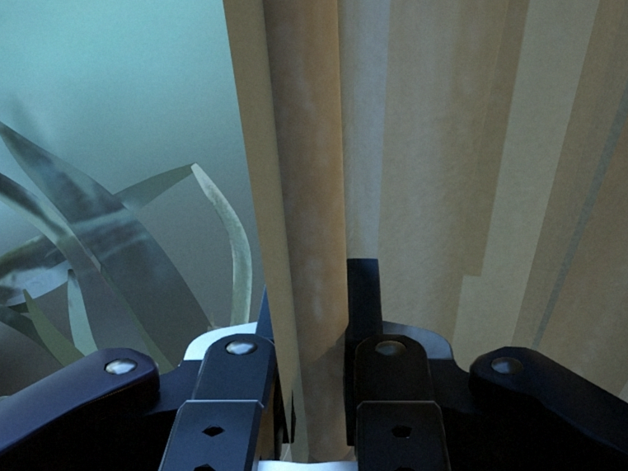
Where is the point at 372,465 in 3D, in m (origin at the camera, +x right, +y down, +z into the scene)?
(0.007, 0.029, 0.119)

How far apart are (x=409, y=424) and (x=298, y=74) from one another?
5.0cm

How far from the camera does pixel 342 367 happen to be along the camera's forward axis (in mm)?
177

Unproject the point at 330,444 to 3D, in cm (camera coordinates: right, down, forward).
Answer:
(0.3, 4.5, 20.2)

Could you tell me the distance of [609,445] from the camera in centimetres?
12.8

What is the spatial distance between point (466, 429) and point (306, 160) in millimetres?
54

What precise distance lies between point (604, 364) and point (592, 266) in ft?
0.232

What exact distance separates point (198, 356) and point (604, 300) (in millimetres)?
166

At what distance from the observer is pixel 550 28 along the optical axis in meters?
0.160

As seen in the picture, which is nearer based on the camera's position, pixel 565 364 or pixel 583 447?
pixel 583 447

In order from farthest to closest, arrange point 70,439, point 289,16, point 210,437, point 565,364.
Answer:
point 565,364 → point 70,439 → point 210,437 → point 289,16

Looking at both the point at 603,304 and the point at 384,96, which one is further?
the point at 603,304

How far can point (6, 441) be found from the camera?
13.3 centimetres

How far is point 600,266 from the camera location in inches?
10.64

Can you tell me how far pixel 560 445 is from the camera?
5.72 inches

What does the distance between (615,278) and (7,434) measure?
19.7 centimetres

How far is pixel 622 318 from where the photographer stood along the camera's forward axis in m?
0.299

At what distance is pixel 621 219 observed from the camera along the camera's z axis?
25.1cm

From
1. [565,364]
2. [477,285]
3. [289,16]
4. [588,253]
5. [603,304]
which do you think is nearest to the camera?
[289,16]

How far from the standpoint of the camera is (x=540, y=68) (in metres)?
0.167

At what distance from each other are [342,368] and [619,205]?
10.6 centimetres

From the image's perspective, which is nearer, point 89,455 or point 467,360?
point 89,455

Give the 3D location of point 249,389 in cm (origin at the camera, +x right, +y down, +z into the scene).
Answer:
(-1.0, 2.3, 14.4)
